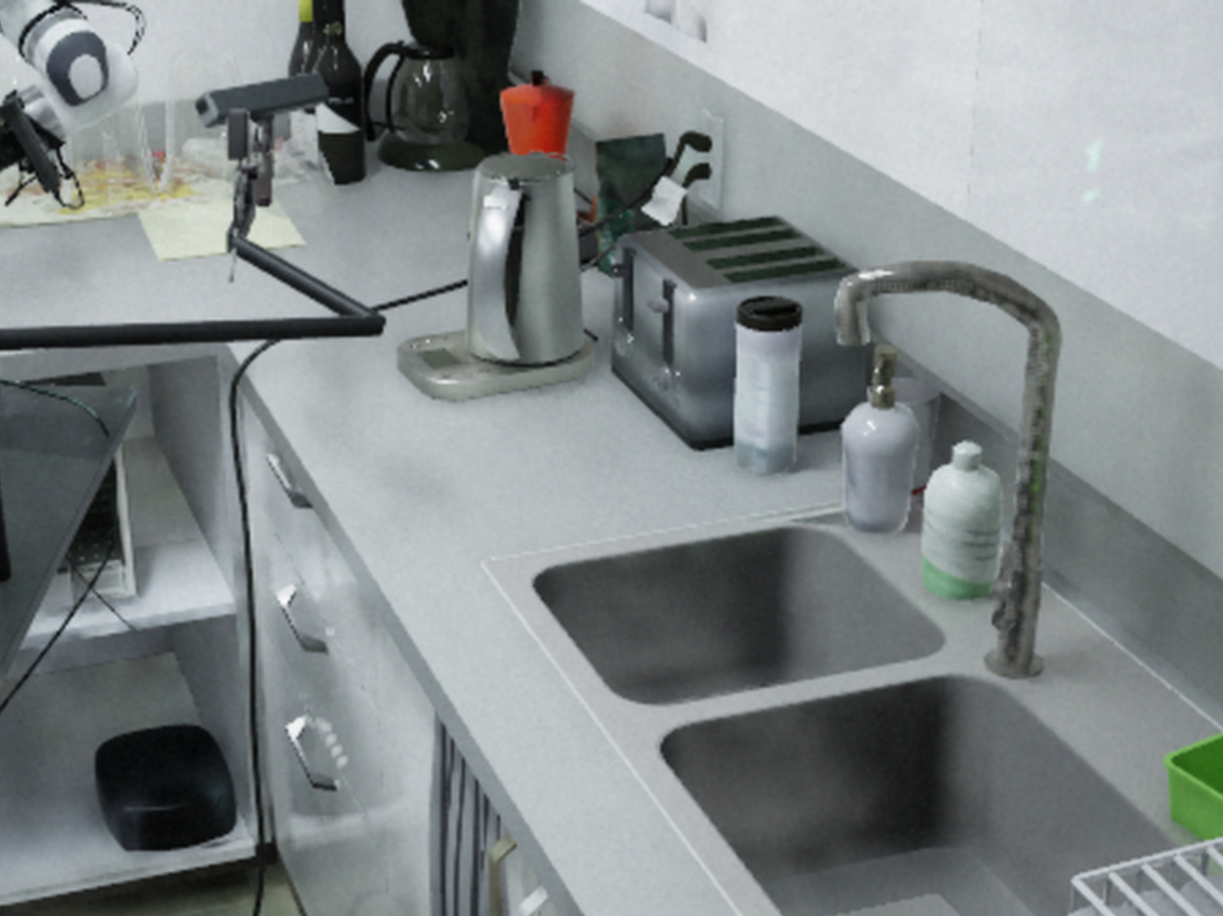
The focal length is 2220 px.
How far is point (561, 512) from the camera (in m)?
2.346
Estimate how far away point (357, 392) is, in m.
2.666
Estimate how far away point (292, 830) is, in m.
3.086
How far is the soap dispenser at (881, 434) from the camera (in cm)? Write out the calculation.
True span ≈ 19.8 cm
Opposite edges: (881, 345), (881, 535)
Span in the image = 535 − 345 = 190 px
Distance from the camera = focal length × true span ÷ span in the image = 2220 × 19.8 ÷ 190 = 231.3 cm
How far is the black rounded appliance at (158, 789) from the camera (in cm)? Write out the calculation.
True span ≈ 20.1 cm
Opposite edges: (98, 799), (233, 777)
Span in the image = √((233 − 98)² + (799 − 777)²) = 137 px
Distance from the camera = focal length × true span ÷ span in the image = 2220 × 20.1 ÷ 137 = 325.7 cm
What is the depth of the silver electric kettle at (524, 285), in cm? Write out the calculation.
True span ≈ 25.0 cm
Opposite edges: (524, 155), (524, 366)
Span in the image = 366 − 155 = 211 px
Distance from the camera = focal length × true span ÷ span in the image = 2220 × 25.0 ÷ 211 = 263.0 cm
